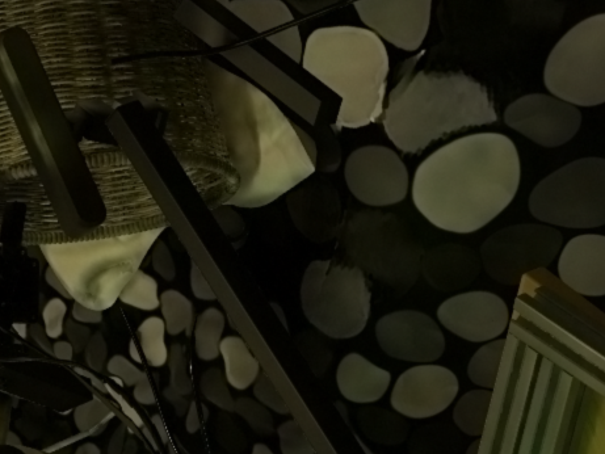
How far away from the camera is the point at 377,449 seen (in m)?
4.143

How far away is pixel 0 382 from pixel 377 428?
0.446m

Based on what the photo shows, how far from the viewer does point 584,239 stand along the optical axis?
13.132ft

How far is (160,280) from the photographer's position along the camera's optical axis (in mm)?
4263

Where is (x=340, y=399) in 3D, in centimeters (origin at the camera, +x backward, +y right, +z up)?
(-411.7, 3.5, -16.0)

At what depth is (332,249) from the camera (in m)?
4.061

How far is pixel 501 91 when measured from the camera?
3897mm

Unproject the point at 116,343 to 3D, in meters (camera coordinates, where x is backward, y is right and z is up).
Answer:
(-4.338, -0.183, -0.114)

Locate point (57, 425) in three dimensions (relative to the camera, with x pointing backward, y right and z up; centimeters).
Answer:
(-446.2, -24.7, -20.0)

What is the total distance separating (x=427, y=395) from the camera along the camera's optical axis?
4.096 metres

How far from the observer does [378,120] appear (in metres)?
3.947

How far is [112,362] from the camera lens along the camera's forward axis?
4.346 m

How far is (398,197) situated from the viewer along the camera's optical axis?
398.0 centimetres

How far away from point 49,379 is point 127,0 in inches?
14.92
